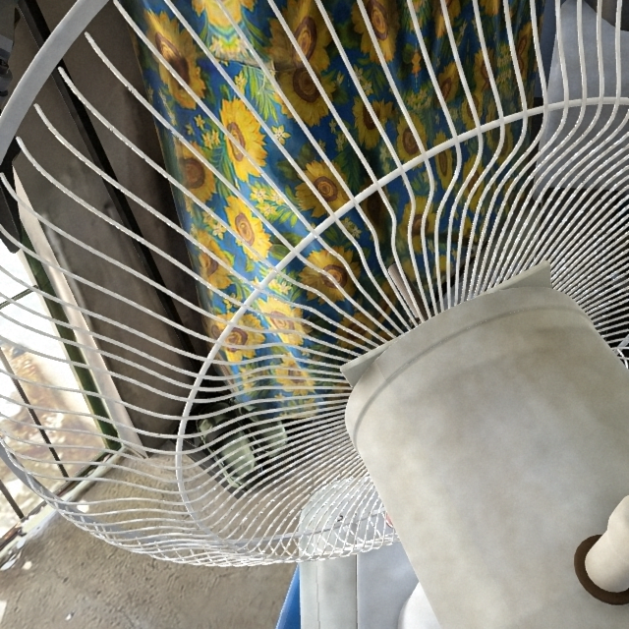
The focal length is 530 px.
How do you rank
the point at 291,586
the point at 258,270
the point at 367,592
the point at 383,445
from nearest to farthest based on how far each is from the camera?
1. the point at 383,445
2. the point at 367,592
3. the point at 291,586
4. the point at 258,270

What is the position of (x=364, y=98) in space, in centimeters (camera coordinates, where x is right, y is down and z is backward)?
(1.4, -6.0, -14.8)

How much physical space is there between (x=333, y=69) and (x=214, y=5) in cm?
19.9

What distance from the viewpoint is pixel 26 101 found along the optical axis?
152mm

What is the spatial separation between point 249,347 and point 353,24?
0.83m

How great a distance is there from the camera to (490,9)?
3.780 ft

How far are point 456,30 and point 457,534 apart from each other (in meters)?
1.15

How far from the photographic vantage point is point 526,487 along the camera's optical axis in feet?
0.53

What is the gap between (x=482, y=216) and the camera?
1.47 meters

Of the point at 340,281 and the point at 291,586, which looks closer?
the point at 291,586

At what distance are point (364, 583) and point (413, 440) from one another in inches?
13.89

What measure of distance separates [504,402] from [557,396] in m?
0.02

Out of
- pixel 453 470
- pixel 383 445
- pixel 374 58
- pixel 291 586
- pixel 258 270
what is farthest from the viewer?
pixel 258 270

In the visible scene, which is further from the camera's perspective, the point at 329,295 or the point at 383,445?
the point at 329,295

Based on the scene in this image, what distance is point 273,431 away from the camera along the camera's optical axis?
121.0 cm

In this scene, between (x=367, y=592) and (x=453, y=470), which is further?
(x=367, y=592)

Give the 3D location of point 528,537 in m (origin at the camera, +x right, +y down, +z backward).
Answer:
(0.063, 0.066, -0.156)

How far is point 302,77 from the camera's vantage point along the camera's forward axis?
2.636 ft

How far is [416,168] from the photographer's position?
1119 millimetres

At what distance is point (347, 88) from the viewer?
2.878 ft

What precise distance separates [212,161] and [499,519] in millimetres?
845

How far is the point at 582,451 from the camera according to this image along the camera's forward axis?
0.534ft

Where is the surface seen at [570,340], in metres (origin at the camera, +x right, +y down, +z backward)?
(0.093, 0.009, -0.192)
